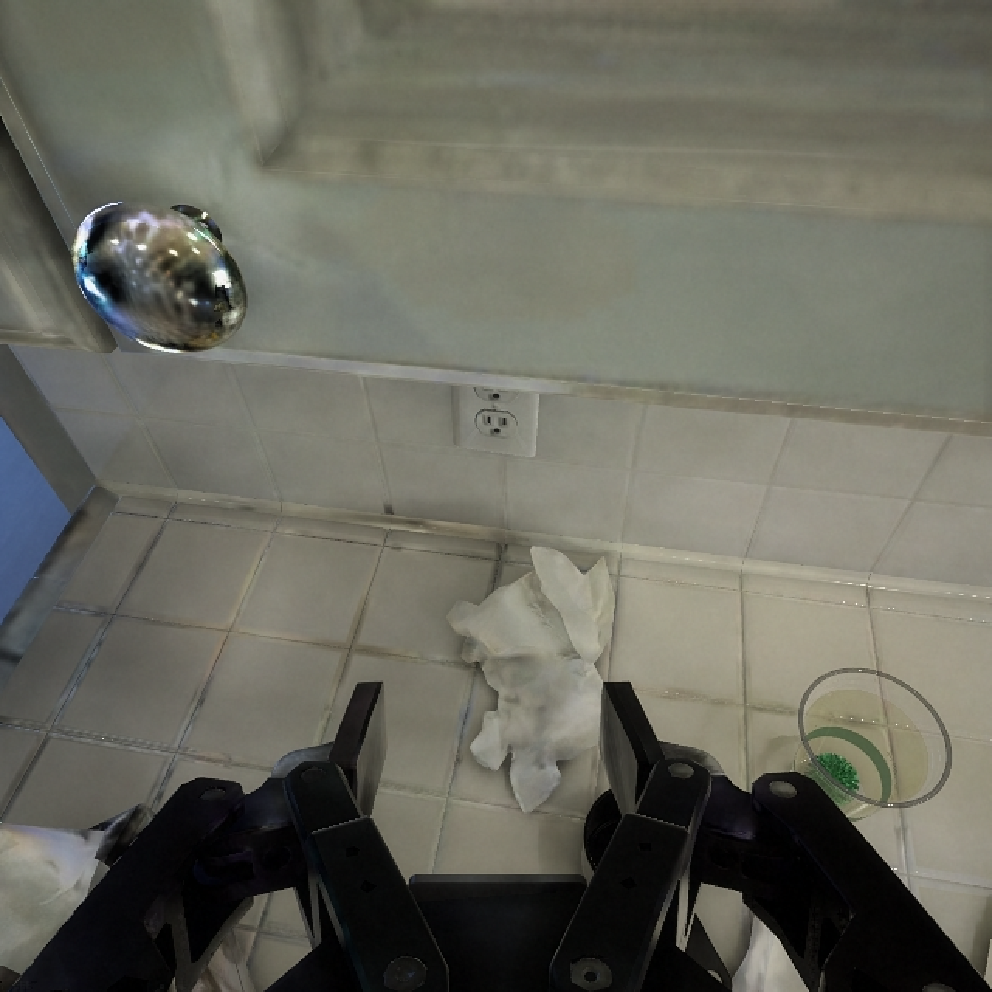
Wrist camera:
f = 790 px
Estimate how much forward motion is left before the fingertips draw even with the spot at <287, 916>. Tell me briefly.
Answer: About 269 millimetres along the axis.
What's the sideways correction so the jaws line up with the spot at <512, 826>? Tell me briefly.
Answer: Just about 13 millimetres to the right.
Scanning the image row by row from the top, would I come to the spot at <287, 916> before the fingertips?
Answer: No.
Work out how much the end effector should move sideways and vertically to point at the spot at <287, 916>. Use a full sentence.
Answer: 146 millimetres to the left and 323 millimetres down should do it.
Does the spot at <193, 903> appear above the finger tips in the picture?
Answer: No.
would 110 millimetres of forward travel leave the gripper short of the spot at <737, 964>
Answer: yes
